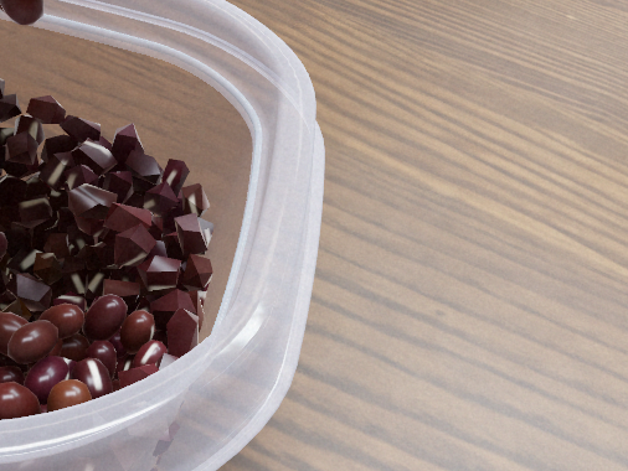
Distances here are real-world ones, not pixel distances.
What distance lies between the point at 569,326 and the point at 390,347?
0.163ft

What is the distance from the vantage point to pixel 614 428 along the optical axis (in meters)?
0.210

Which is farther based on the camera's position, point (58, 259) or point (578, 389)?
point (578, 389)

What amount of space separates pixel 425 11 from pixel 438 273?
14.3 centimetres

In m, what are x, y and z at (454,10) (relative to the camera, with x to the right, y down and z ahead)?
(0.055, -0.088, 0.349)

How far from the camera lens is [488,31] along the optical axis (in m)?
0.341

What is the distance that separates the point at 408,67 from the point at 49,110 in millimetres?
159

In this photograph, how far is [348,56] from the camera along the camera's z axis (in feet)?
1.019

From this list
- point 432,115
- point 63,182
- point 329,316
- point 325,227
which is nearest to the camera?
point 63,182

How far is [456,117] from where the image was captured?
0.294m

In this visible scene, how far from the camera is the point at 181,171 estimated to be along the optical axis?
182 mm

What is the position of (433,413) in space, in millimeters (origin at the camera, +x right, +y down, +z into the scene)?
(27, 40, 205)

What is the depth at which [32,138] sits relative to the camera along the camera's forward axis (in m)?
0.180

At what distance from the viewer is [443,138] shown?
284 millimetres

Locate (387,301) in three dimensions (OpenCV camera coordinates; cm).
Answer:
(1.9, 1.7, 22.8)

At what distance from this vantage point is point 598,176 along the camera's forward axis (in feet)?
0.928

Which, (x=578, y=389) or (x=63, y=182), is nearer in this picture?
(x=63, y=182)

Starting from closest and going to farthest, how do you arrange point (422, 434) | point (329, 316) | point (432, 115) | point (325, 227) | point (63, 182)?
1. point (63, 182)
2. point (422, 434)
3. point (329, 316)
4. point (325, 227)
5. point (432, 115)

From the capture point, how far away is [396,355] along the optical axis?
215 millimetres

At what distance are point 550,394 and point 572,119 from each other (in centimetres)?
12.4

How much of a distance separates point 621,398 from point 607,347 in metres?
0.016

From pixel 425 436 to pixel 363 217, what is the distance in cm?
7.1

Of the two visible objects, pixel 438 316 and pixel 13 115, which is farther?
pixel 438 316
